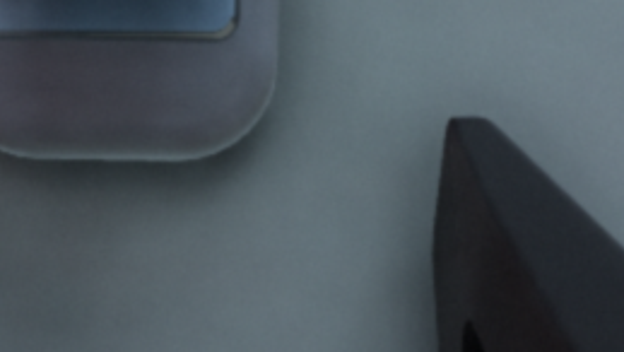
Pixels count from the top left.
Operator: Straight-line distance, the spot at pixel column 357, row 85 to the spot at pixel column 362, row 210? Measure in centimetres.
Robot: 1.1 cm
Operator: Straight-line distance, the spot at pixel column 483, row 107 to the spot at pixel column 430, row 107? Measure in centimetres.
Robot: 0.4 cm
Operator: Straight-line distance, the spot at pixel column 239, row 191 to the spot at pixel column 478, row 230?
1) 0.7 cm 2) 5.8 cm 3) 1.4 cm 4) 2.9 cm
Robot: 4
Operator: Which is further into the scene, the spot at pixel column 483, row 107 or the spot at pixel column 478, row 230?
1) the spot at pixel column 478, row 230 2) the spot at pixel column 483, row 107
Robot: 2
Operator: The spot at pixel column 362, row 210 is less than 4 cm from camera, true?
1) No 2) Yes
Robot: 1
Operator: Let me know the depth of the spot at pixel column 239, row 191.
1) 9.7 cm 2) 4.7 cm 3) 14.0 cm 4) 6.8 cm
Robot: 1
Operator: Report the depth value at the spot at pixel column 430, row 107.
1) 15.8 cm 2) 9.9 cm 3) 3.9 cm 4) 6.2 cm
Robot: 2
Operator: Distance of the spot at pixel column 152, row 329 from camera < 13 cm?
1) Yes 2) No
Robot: 1
